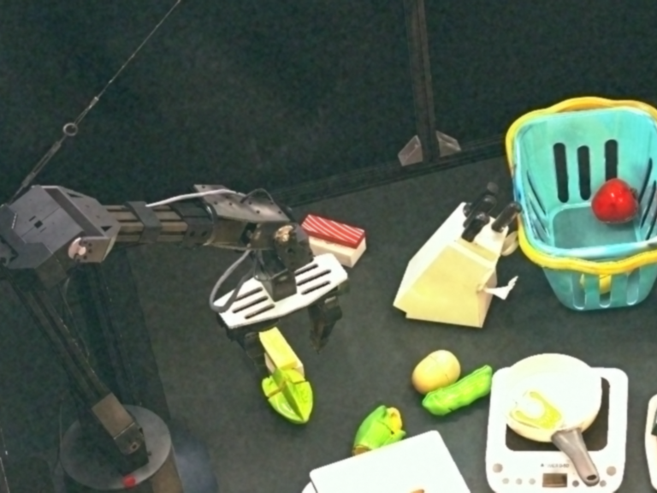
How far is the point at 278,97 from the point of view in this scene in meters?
3.675

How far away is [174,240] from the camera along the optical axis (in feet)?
10.508

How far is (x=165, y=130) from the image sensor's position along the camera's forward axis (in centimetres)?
366.5

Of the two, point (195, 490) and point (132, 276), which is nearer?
point (195, 490)

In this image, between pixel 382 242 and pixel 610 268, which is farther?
pixel 382 242

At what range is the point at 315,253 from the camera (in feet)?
12.142

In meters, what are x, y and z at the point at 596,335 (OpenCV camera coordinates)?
(0.313, 0.104, 3.566)

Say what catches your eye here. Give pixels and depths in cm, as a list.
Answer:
- pan [563,382]: 346.6 cm
- toy star fruit [280,377]: 350.5 cm
- pea pod [446,400]: 348.0 cm
- teal basket [591,256]: 348.7 cm
- knife block [440,264]: 353.0 cm
- toy knife [467,242]: 350.4 cm

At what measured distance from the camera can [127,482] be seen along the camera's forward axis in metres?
3.313

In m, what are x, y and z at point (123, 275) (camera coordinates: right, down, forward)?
(-0.248, 0.035, 3.714)

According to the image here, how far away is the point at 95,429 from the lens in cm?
333.2

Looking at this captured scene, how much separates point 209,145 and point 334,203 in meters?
0.179

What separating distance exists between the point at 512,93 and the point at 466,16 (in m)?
0.148

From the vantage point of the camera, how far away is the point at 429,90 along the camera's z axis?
369.6 cm

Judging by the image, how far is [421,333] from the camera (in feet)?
11.797

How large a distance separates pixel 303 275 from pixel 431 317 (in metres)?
0.243

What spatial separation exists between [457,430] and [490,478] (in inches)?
4.31

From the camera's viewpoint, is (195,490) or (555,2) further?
(555,2)
